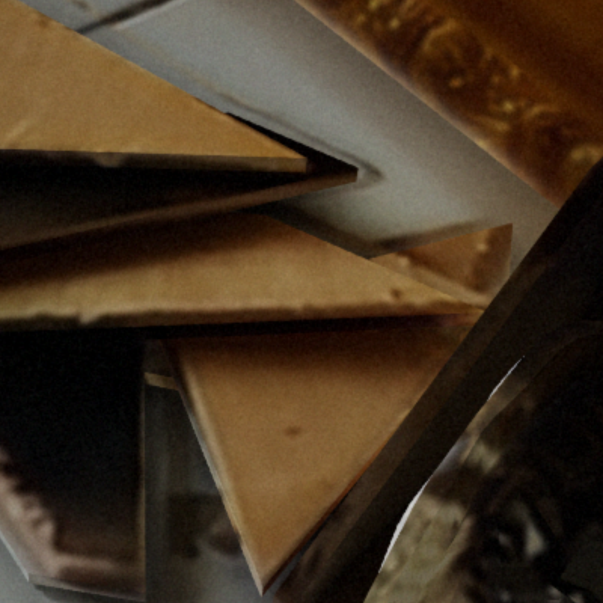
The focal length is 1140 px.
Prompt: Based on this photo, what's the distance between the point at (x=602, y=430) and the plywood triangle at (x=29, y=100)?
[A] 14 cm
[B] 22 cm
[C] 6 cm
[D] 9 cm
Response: A

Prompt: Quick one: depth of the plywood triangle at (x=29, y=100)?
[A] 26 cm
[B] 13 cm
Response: A

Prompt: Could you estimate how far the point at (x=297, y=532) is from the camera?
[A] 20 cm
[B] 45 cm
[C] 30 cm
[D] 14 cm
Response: A

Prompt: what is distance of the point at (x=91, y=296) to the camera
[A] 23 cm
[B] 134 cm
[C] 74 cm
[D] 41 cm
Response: A

